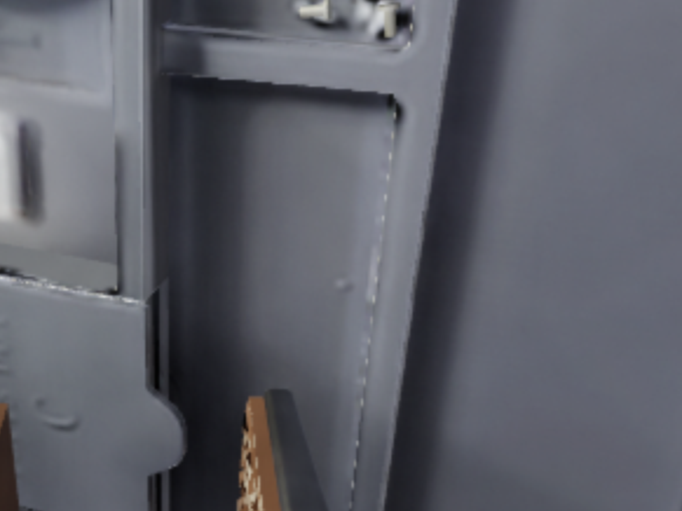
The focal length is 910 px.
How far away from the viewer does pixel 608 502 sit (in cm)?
13.0

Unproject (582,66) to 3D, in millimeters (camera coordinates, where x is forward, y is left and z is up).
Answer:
(111, -26, 21)

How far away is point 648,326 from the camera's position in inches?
4.73

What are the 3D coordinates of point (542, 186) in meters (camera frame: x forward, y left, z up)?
(0.117, -0.024, 0.008)

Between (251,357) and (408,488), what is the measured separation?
0.101 feet

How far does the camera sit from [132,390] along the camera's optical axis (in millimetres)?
131

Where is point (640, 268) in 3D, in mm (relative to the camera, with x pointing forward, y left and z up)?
(118, -35, -2)

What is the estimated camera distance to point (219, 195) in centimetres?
12.7

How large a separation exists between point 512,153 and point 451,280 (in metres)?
0.018

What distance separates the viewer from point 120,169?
119 mm

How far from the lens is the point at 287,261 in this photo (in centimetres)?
12.8

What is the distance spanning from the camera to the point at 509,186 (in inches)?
4.63

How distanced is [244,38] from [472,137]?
3.0cm

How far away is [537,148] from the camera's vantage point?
0.115 meters

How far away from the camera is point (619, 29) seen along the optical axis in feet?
0.357

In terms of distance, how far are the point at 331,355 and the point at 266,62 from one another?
0.042m
